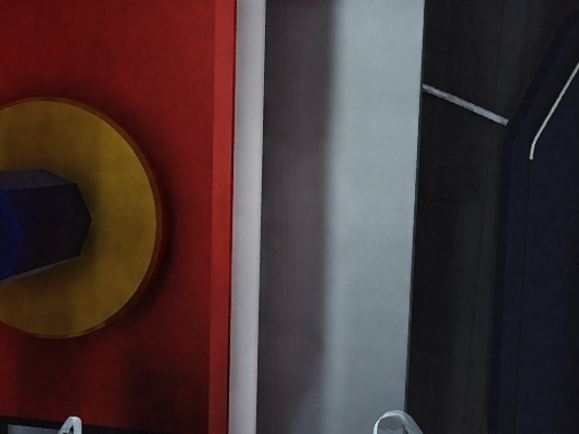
<question>Checking: how far is the spot at <1, 179> from my camera right now?</question>
<answer>~13.8 cm.</answer>
<question>Checking: how far is the spot at <281, 311> from my camera right now?</question>
<answer>~16.3 cm.</answer>
<question>Checking: how far is the spot at <92, 9> from my camera right now?</question>
<answer>~16.1 cm.</answer>
<question>Checking: how far is the spot at <52, 385> from my camera right now?</question>
<answer>~17.1 cm.</answer>
<question>Checking: how far is the spot at <5, 125> from my camera right now?</question>
<answer>~16.0 cm.</answer>
<question>Checking: how far is the spot at <336, 13> from my camera right now?</question>
<answer>~15.5 cm.</answer>
<question>Checking: how far is the spot at <5, 125> from the spot at <210, 126>?</question>
<answer>~4.4 cm.</answer>
